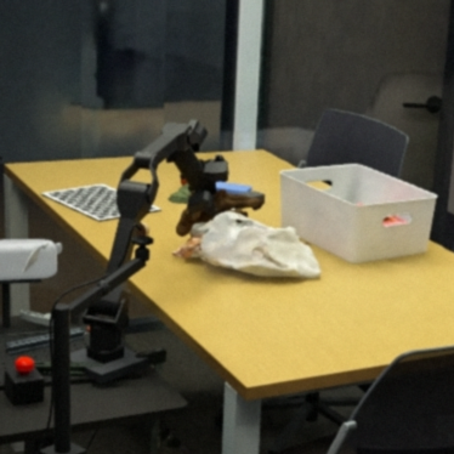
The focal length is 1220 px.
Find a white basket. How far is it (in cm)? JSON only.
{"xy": [364, 242], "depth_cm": 322.1}
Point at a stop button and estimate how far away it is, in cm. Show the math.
Position in the image: (17, 385)
Opposite edges: (24, 356), (24, 404)
Size in the image = 404 - 356 = 48 px
True size: about 10.1 cm
Distance = focal length * true size / size in the image = 1220 * 10.1 / 48 = 256.7 cm
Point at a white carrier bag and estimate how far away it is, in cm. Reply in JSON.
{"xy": [232, 247], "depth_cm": 304.3}
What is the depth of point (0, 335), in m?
2.908
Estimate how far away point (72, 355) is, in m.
2.800
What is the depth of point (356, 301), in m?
2.972
